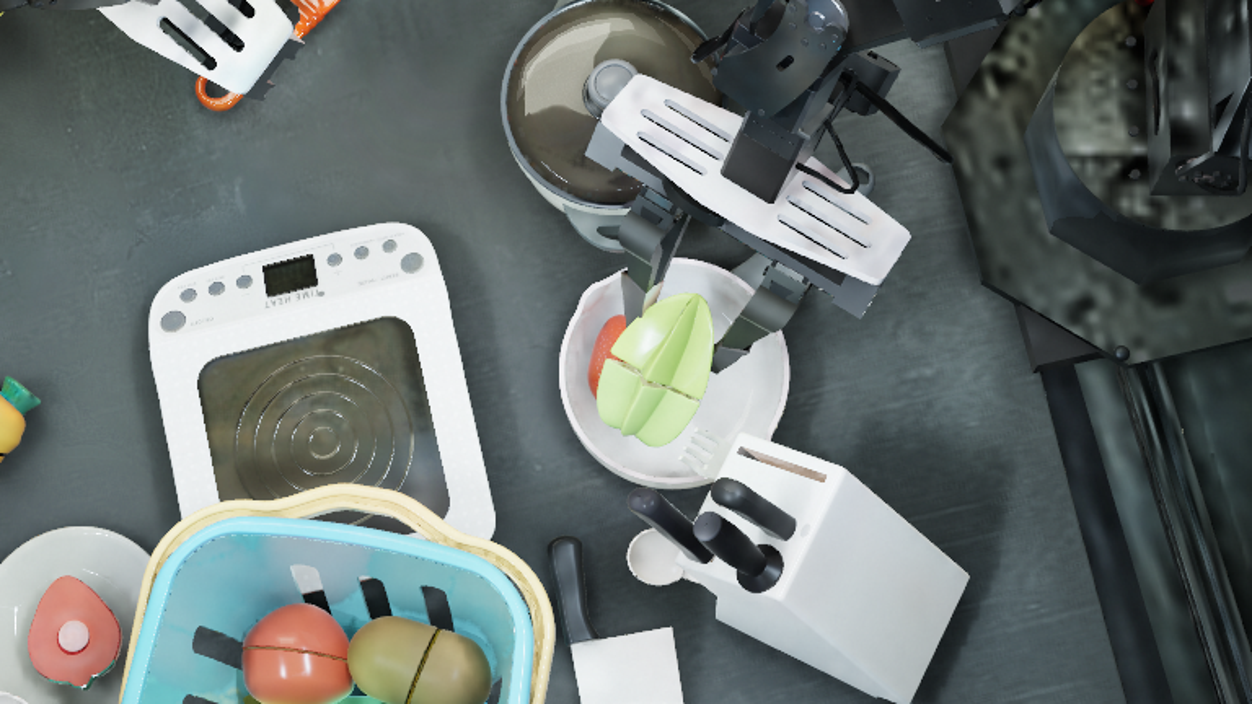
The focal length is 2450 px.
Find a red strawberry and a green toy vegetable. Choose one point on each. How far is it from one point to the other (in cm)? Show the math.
Red strawberry: pixel (83, 649), depth ≈ 121.2 cm
Green toy vegetable: pixel (688, 341), depth ≈ 118.2 cm
Offset in the image plane ≈ 33.6 cm
Depth offset = 121.2 - 118.2 = 3.0 cm
Distance = √(offset in the image plane² + depth offset²) = √(33.6² + 3.0²) = 33.7 cm
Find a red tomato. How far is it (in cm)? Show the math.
Location: (300, 634)
Edge pixels: (254, 624), (345, 634)
Apparent span = √((345 - 254)² + (634 - 624)²) = 92 px
Real span ≈ 4.4 cm
Distance = focal length · real span / apparent span = 2450 · 4.4 / 92 = 117.2 cm
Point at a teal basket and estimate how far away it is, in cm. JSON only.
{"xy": [227, 564], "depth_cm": 114.9}
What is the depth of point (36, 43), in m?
1.323
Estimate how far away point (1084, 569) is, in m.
1.233
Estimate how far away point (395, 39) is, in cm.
131.7
